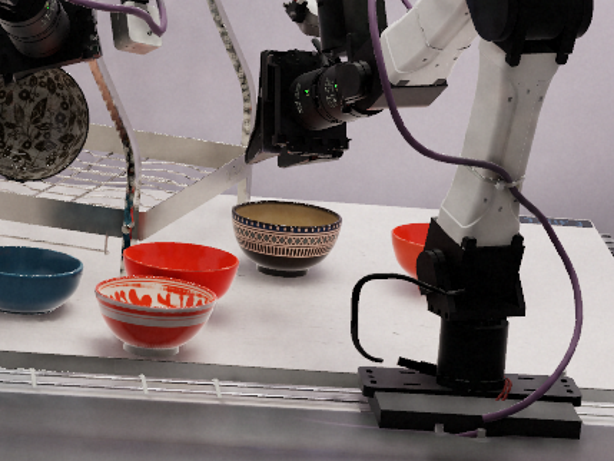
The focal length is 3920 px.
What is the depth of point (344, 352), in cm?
374.2
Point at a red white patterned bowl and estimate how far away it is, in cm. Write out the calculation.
Pixel: (175, 315)
Edge pixels: (101, 317), (208, 317)
Apparent size = 208 − 101 = 107 px
Real size ≈ 10.0 cm
Depth = focal length × real size / apparent size = 3920 × 10.0 / 107 = 366.4 cm
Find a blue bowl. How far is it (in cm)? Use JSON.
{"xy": [42, 292], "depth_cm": 375.5}
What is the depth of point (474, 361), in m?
3.56
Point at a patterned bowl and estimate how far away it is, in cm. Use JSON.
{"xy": [36, 106], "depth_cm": 382.0}
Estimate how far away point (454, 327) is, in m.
3.56
